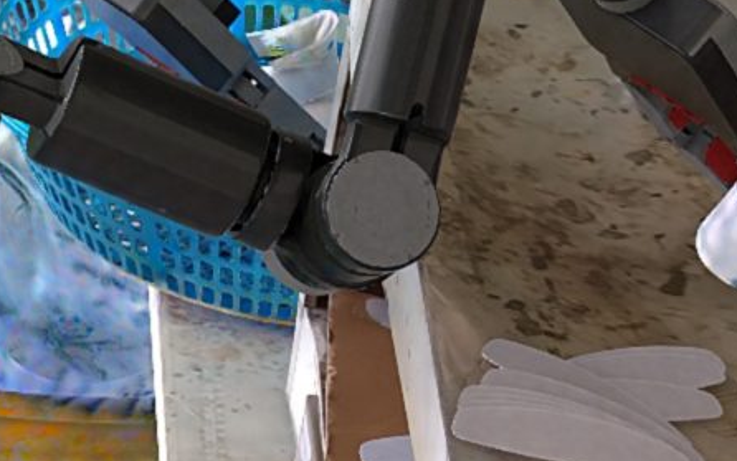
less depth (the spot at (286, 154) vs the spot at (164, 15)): the spot at (286, 154)
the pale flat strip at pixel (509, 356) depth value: 4.22 m
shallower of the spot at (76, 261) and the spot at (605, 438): the spot at (605, 438)
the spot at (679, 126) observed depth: 4.33 m
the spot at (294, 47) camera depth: 5.22 m
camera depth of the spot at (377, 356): 4.73 m
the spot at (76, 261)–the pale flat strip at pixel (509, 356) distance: 1.40 m
